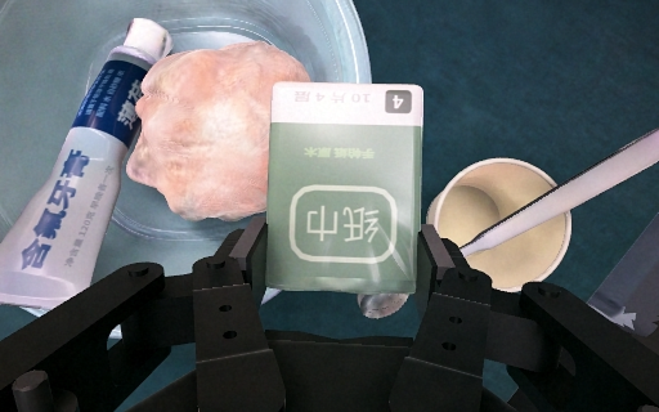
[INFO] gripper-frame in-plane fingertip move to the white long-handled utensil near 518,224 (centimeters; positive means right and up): +9.1, -1.6
